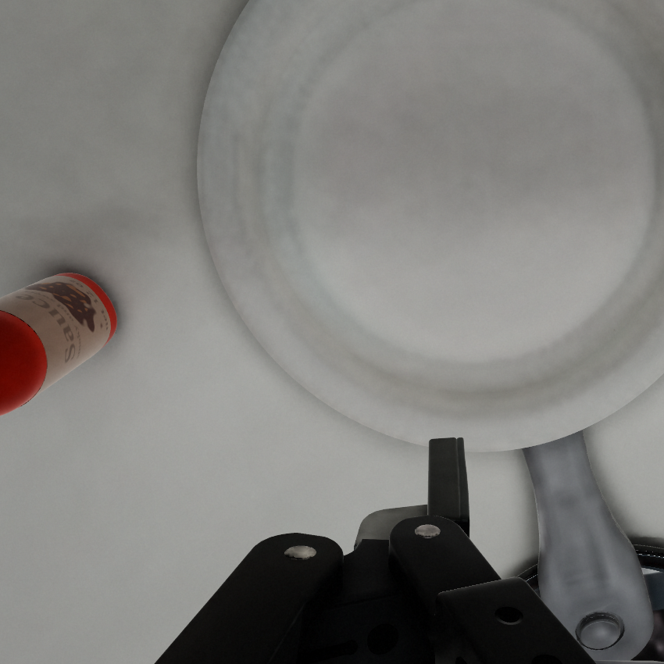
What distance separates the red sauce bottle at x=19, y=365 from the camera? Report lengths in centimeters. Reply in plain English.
Maybe 23 centimetres.
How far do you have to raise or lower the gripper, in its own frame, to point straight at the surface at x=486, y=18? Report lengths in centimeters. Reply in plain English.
Move the gripper 10 centimetres up.
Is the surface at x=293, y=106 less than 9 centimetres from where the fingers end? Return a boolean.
False
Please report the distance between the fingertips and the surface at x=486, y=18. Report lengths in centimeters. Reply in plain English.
Distance is 15 centimetres.
